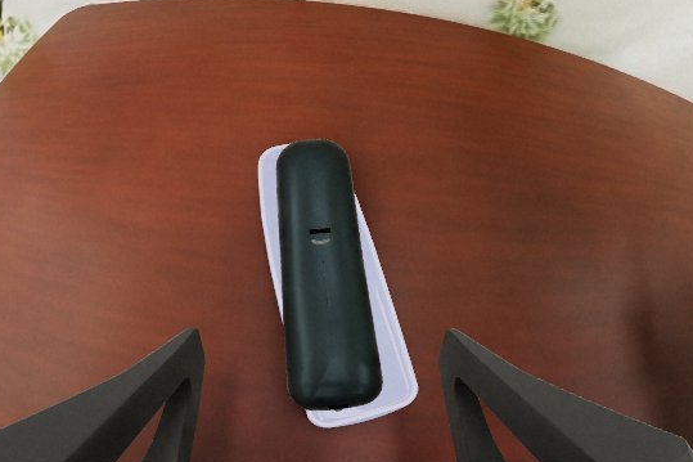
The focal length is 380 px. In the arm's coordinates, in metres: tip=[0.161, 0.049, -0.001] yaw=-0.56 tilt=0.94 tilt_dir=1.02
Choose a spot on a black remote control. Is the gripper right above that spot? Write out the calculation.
Black remote control: pixel (334, 353)
Going straight down, the gripper lands at: (322, 366)
Offset right in the image ~ 0.006 m
Offset up in the image ~ 0.006 m
Image right, in the arm's axes = (cos(yaw), sin(yaw)) = (cos(-0.56), sin(-0.56)) = (0.847, -0.531)
Image up, in the arm's axes = (-sin(yaw), cos(yaw)) = (0.531, 0.847)
Move = offset right * image right + offset up * image up = 0.006 * (0.847, -0.531) + 0.006 * (0.531, 0.847) = (0.008, 0.002) m
Target = tip + move = (0.161, 0.049) + (0.008, 0.002) = (0.169, 0.051) m
Length of the move = sqrt(0.008**2 + 0.002**2) = 0.008 m
Lined up (within 0.02 m)? 0.008 < 0.02, so yes
